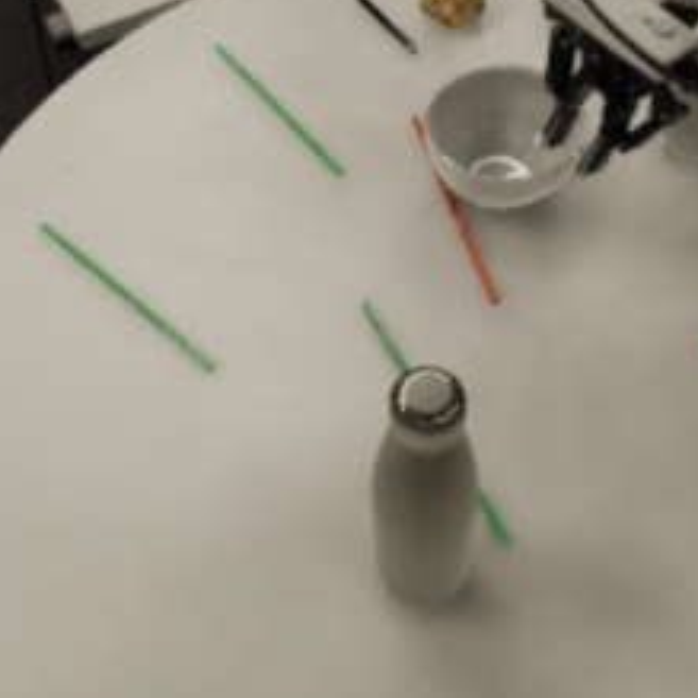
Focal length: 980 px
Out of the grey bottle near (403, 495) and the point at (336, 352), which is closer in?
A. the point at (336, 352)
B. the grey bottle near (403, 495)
B
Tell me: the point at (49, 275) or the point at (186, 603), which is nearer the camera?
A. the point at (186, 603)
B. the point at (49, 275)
A
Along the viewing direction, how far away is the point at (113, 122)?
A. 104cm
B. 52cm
A
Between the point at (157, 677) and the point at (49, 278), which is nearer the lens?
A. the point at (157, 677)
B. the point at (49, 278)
A
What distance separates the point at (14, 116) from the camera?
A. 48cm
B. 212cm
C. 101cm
B
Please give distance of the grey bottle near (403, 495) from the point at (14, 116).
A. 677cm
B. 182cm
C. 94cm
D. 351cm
B
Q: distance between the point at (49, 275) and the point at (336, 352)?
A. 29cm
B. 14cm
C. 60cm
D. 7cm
A
